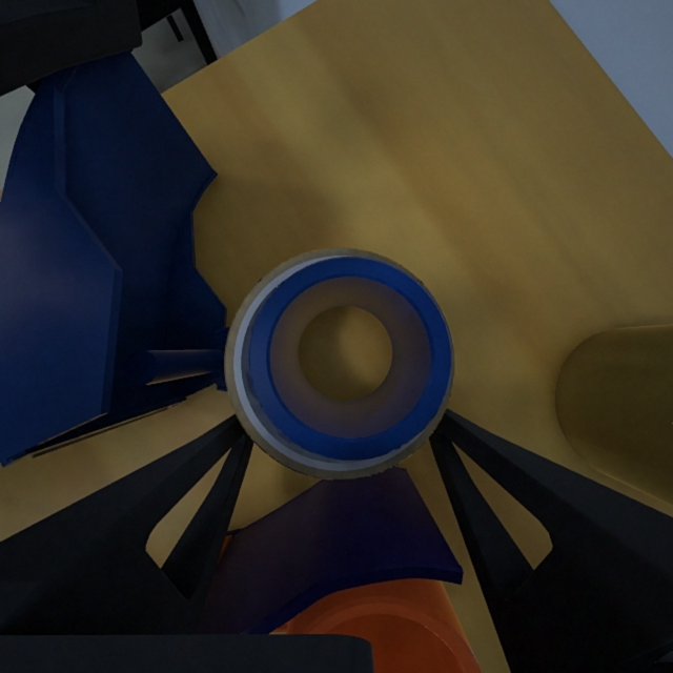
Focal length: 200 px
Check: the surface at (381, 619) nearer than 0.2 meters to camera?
Yes
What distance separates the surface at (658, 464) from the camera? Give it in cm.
8.4 centimeters
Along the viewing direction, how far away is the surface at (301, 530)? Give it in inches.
3.6 inches
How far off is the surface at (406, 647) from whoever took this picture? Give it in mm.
98 millimeters
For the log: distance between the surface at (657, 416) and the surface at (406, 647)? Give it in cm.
15.4 centimeters
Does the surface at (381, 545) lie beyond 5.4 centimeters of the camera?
Yes
